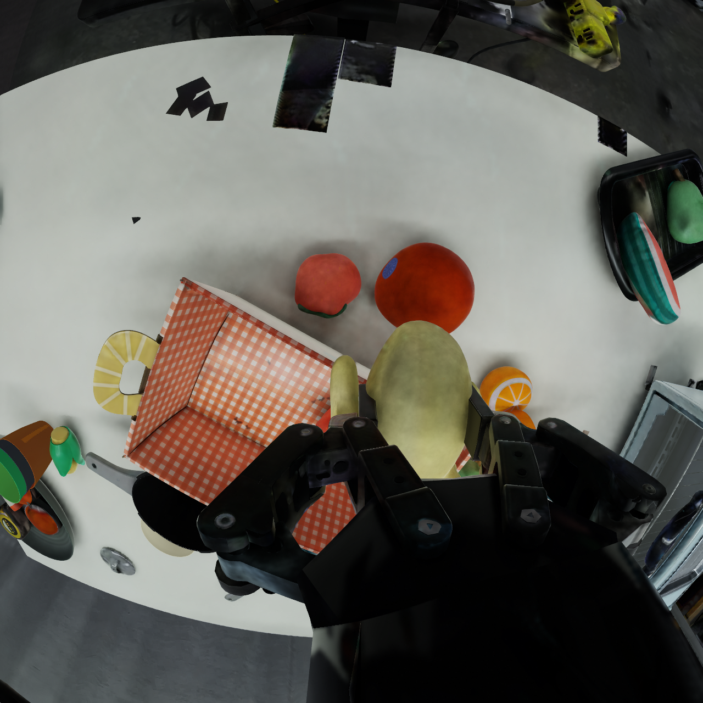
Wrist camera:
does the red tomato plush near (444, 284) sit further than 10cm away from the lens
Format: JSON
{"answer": true}
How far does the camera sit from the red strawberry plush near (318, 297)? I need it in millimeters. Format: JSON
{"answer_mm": 281}
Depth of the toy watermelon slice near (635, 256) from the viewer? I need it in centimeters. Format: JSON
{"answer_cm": 27.4}
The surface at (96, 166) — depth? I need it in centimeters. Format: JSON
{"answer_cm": 26.5}
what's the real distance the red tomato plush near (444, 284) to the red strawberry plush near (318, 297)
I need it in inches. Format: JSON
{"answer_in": 4.0}
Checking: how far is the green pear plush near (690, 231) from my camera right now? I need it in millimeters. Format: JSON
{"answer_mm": 267}
